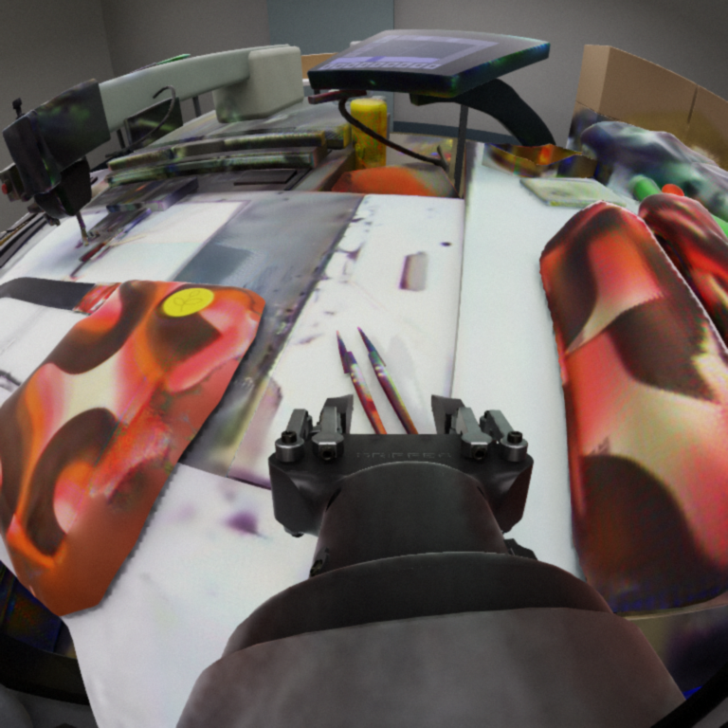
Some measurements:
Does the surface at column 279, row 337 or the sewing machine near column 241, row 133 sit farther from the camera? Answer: the sewing machine near column 241, row 133
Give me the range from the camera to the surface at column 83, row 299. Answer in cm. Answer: 35.1 cm
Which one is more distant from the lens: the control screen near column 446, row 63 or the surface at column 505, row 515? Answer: the control screen near column 446, row 63
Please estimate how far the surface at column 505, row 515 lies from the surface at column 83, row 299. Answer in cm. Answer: 48.0 cm
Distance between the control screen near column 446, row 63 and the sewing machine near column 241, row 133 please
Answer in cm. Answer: 50.1 cm
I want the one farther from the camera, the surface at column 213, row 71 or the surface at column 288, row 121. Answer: the surface at column 288, row 121
